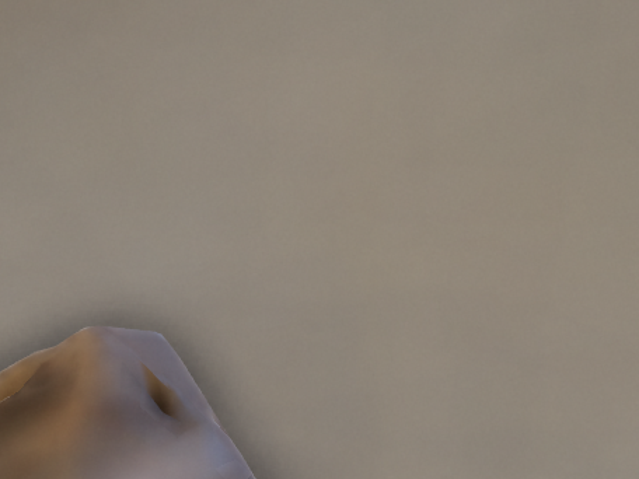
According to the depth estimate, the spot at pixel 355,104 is 51 centimetres from the camera.
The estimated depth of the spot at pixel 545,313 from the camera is 51 centimetres.
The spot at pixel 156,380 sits 47 centimetres from the camera.
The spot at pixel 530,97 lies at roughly 51 centimetres from the camera.
